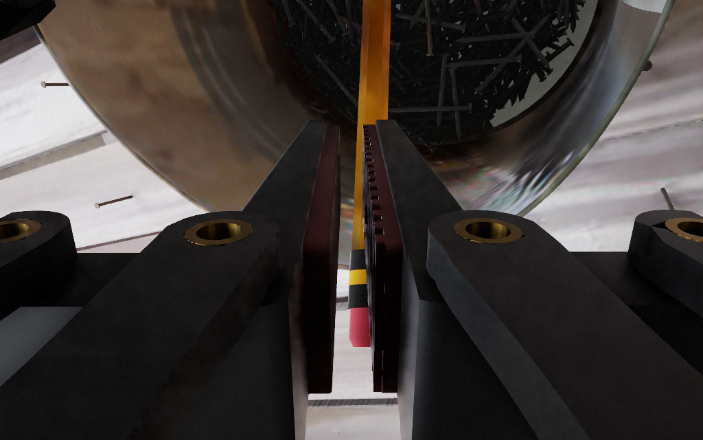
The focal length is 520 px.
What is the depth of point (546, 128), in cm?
20.0
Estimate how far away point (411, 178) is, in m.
0.078
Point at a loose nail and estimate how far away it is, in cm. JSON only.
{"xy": [403, 109], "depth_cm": 23.6}
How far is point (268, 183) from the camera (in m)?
0.076
